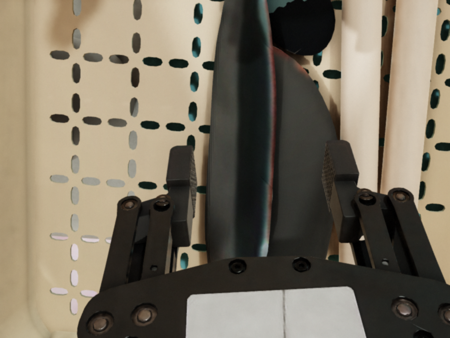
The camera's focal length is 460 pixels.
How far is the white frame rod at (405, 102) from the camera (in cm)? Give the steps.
Physical size ≈ 1.9 cm
Endpoints: (388, 101), (427, 105)
Apparent size = √((427 − 388)² + (105 − 101)²) = 39 px
Distance from the camera = focal length × physical size / apparent size = 460 × 1.9 / 39 = 22.4 cm
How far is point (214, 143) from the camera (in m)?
0.230
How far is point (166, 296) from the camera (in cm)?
11.2
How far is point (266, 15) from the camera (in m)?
0.217
